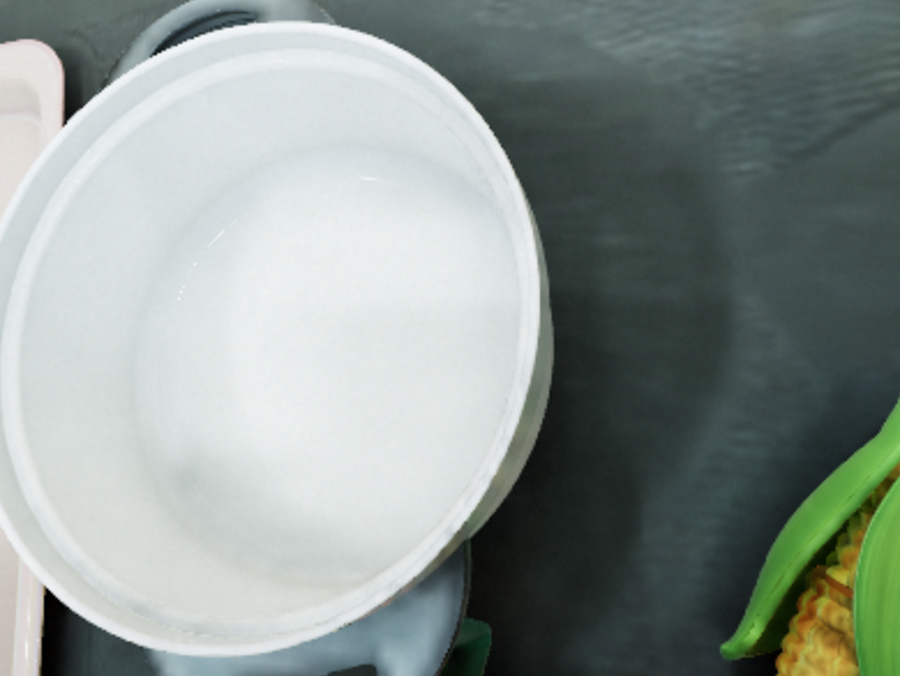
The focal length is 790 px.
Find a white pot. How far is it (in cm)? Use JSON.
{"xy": [370, 321], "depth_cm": 19.0}
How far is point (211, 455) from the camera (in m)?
0.20
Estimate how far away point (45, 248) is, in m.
0.17
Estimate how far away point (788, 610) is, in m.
0.15
